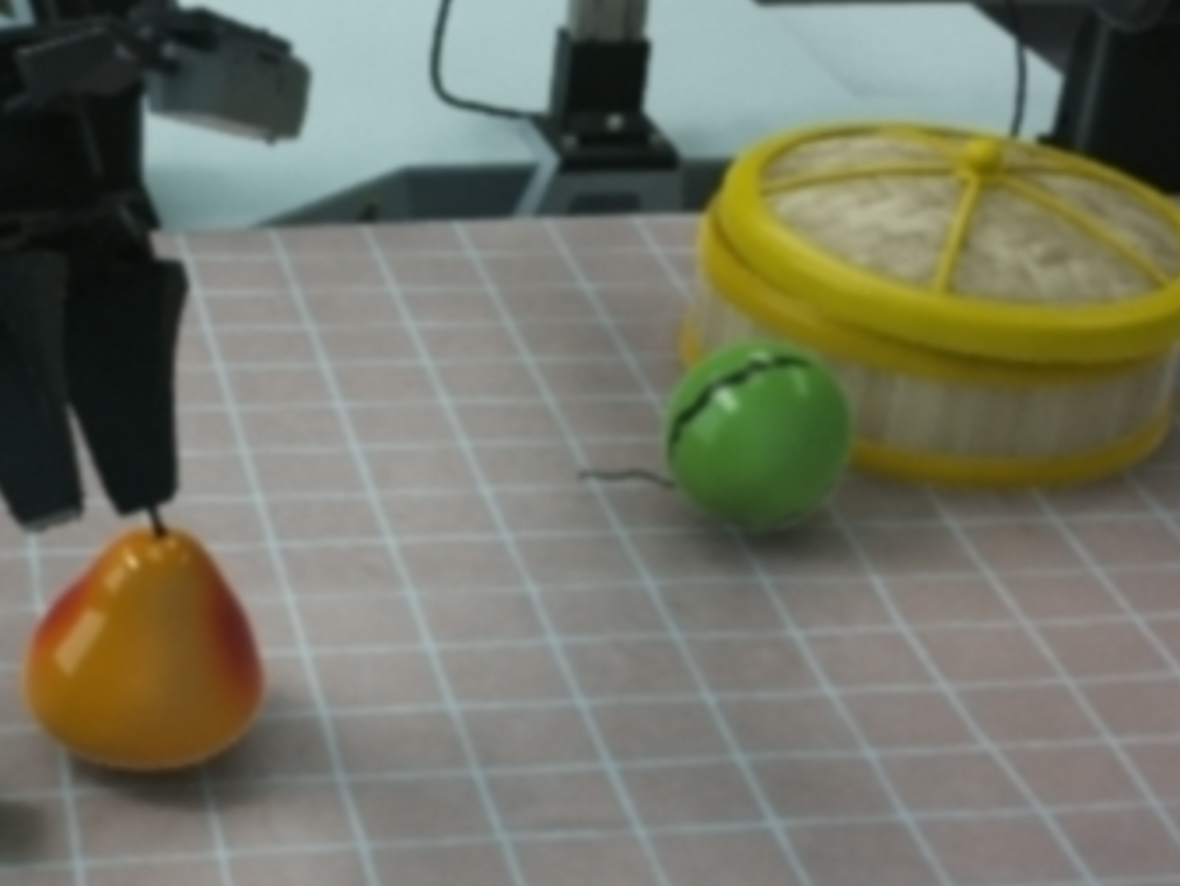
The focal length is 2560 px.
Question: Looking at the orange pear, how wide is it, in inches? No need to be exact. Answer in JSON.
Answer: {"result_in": 3}

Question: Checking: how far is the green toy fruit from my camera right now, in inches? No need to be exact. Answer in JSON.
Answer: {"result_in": 40}

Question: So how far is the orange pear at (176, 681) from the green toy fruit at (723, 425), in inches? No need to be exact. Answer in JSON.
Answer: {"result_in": 11}

